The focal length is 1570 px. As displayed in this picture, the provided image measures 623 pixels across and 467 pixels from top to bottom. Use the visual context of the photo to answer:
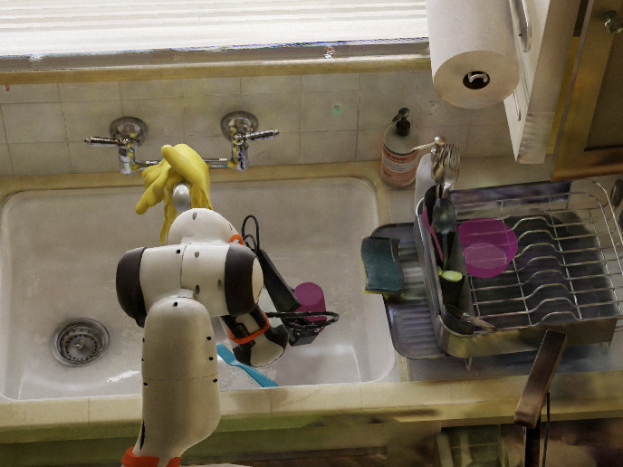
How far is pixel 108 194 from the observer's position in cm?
303.2

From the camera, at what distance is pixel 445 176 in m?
2.803

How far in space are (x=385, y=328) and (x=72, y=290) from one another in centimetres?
63.8

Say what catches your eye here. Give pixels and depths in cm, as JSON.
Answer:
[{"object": "dish rack", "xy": [580, 328], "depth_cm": 267.7}, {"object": "yellow gloves", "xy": [154, 180], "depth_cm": 280.4}, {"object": "sponge", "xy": [389, 271], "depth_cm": 279.7}]

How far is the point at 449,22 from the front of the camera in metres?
2.387

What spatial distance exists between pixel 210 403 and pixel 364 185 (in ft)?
2.976

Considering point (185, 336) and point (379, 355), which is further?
point (379, 355)

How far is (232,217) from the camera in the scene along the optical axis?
10.118 feet

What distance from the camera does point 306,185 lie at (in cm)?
305.4

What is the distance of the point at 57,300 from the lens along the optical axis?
305.2 centimetres

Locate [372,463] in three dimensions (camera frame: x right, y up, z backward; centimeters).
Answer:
(11.1, -41.7, -283.6)

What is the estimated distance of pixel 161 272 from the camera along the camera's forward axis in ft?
7.497

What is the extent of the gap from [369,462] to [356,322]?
307 mm

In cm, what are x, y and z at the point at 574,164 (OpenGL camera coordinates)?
(43.0, 11.3, -255.0)

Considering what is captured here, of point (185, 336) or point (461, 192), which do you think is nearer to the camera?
point (185, 336)

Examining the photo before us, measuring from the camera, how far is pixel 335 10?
2735 millimetres

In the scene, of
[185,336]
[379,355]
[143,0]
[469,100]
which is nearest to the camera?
[185,336]

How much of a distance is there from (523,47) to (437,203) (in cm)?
41.3
